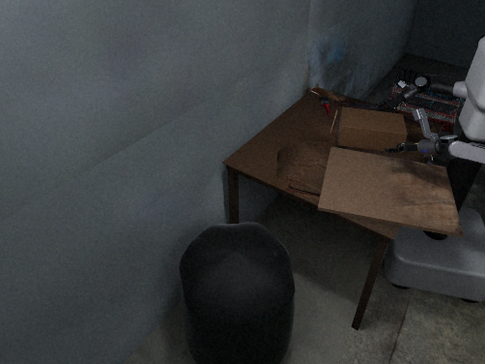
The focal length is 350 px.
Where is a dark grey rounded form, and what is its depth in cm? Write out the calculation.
Location: (248, 274)
Endpoints: (182, 308), (294, 297)
Size in the image = sqrt((294 - 182)**2 + (308 - 297)**2) = 113 px
True size ~ 41.4 cm
Distance = focal length * true size / size in the image = 350 * 41.4 / 113 = 128.2 cm
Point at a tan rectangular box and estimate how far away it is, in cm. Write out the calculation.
Location: (385, 127)
Endpoints: (339, 126), (407, 134)
Size in the image = sqrt((407 - 339)**2 + (134 - 126)**2) = 68 px
True size ~ 31.8 cm
Distance = focal length * true size / size in the image = 350 * 31.8 / 68 = 163.7 cm
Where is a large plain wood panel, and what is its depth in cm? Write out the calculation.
Location: (393, 202)
Endpoints: (324, 177), (454, 202)
Size in the image = sqrt((454 - 324)**2 + (202 - 177)**2) = 132 px
True size ~ 52.9 cm
Distance = focal length * true size / size in the image = 350 * 52.9 / 132 = 140.3 cm
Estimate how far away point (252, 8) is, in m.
1.484
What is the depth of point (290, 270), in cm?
139.6
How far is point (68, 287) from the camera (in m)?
1.125
